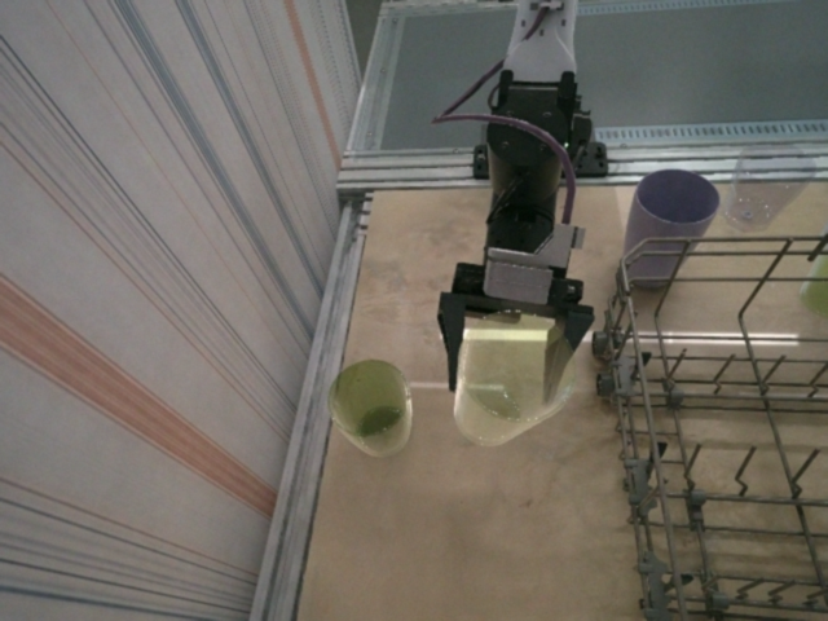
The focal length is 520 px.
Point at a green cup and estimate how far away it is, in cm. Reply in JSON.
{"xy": [510, 386], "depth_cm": 47.6}
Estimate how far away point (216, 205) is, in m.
0.476
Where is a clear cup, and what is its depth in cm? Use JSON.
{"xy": [763, 175], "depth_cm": 67.6}
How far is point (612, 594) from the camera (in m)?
0.471
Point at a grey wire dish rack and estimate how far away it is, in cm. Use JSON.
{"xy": [611, 388], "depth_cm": 55.0}
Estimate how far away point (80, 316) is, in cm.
31.9
